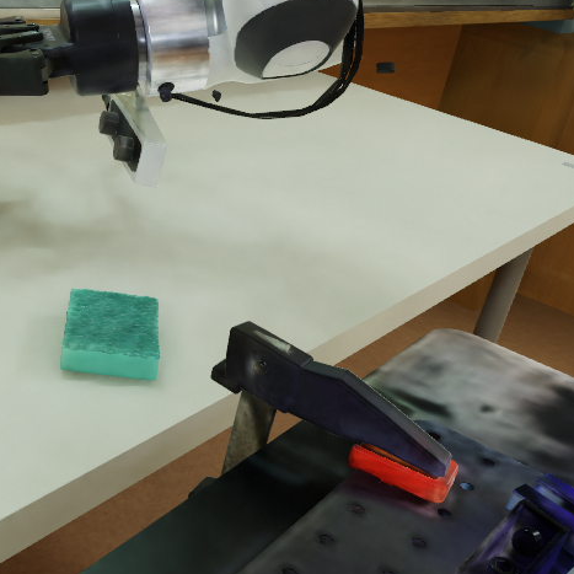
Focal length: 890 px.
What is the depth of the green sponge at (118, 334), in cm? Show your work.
Real size ≈ 5.9 cm
Opposite edges: (65, 328), (158, 339)
Size in the image = sqrt((158 - 65)^2 + (339 - 328)^2) = 94 px
Depth = focal length * real size / size in the image = 890 * 5.9 / 94 = 55.9 cm
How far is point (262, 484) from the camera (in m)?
0.357
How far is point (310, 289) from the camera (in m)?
0.728
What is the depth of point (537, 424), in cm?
44.5
